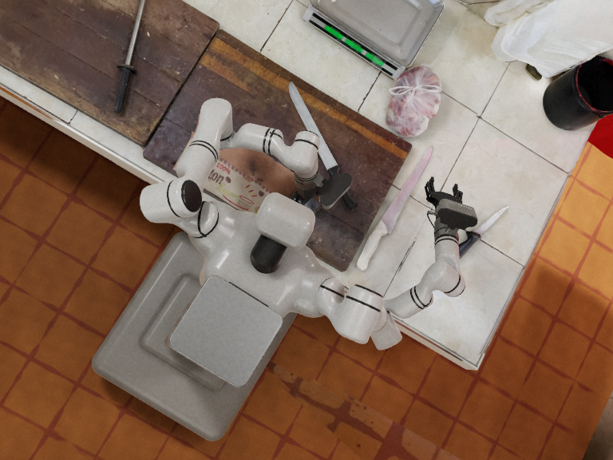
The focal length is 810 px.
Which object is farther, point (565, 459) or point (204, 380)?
point (565, 459)

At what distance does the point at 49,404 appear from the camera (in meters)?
2.86

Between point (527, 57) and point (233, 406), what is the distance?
1.44 metres

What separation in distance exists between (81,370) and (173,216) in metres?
1.45

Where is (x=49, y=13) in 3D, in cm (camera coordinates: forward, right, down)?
(211.0, -66.6, -56.1)

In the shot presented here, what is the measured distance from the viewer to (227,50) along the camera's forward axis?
2.18 metres

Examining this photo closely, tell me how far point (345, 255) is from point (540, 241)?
1.41m

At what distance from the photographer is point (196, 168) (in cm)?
169.4

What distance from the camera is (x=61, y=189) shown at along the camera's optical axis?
2.97 meters

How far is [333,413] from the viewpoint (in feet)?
9.95

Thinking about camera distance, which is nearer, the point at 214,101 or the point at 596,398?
the point at 214,101

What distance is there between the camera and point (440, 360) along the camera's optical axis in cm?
313.5

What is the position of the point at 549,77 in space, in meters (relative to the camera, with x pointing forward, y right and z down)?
(2.277, 0.694, -0.436)

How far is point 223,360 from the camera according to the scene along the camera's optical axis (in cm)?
152.5

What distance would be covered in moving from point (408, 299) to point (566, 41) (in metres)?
0.79

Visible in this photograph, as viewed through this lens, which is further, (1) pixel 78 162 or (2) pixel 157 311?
(1) pixel 78 162

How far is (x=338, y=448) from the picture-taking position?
301.8cm
